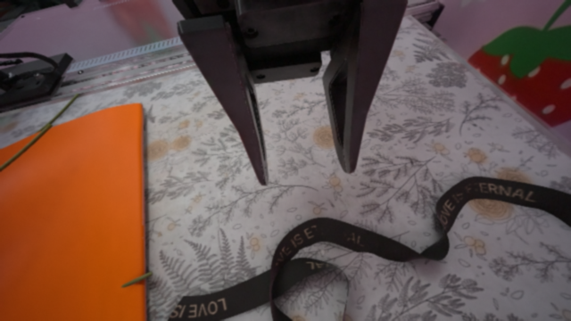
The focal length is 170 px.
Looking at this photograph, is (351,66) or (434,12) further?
(434,12)

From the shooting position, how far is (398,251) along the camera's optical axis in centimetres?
15.9

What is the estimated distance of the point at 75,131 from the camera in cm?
26.7

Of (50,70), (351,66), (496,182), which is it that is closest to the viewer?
(351,66)

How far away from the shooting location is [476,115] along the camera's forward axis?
0.734 ft

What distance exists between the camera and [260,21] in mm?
72

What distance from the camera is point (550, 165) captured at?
7.31 inches

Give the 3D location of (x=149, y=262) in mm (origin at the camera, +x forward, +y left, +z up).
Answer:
(189, 154, -115)

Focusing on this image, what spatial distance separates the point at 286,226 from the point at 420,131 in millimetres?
214

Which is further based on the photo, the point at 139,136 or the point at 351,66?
the point at 139,136

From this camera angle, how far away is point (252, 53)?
4.11 inches

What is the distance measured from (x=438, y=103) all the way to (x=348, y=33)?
9.70 inches

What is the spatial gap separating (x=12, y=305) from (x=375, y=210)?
389 mm

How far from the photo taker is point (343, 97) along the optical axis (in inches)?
4.61

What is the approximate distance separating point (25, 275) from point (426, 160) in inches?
18.61

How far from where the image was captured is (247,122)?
82 millimetres

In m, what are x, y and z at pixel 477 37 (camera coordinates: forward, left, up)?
(0.299, -0.343, 0.219)
